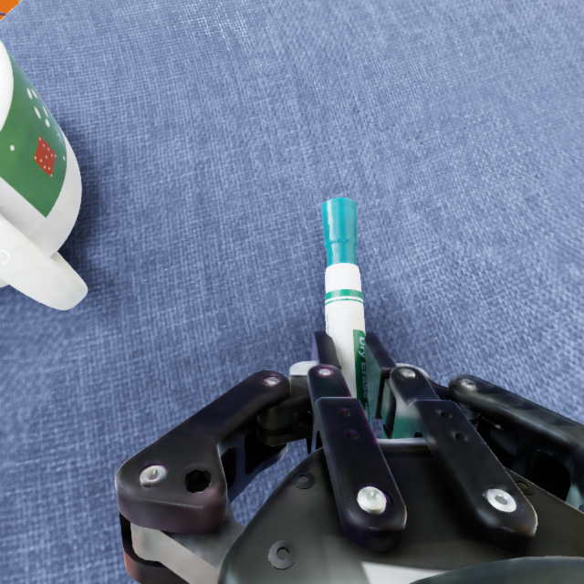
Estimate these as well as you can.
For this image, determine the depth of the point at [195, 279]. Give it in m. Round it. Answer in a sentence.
The point at [195, 279] is at a depth of 0.21 meters.

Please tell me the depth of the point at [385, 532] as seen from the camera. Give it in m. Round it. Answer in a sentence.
The camera sees the point at [385, 532] at a depth of 0.06 meters.

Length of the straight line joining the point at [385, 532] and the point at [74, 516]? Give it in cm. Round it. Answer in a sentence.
Taking depth into account, the point at [385, 532] and the point at [74, 516] are 17 centimeters apart.

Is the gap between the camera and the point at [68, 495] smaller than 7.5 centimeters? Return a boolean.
False

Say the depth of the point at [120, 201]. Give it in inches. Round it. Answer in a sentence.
The point at [120, 201] sits 9 inches from the camera.

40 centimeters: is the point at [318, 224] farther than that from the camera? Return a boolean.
False

